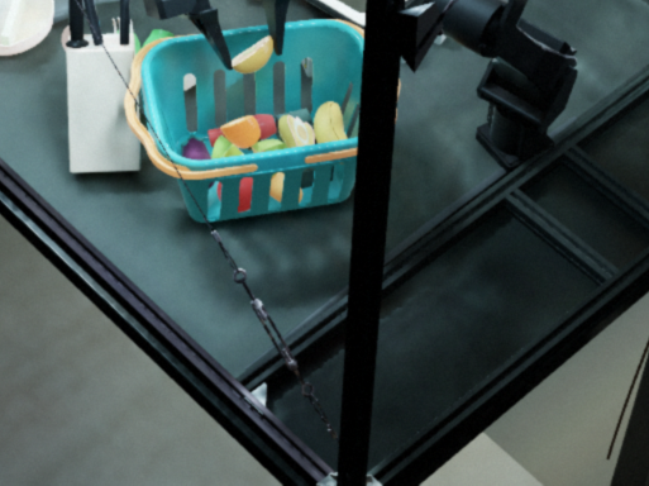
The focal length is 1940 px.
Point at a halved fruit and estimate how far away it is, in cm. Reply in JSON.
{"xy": [249, 62], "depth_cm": 198.0}
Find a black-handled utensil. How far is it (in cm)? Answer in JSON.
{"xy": [75, 17], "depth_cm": 201.4}
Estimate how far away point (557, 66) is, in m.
2.03
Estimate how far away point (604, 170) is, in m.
2.12
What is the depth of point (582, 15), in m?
2.29
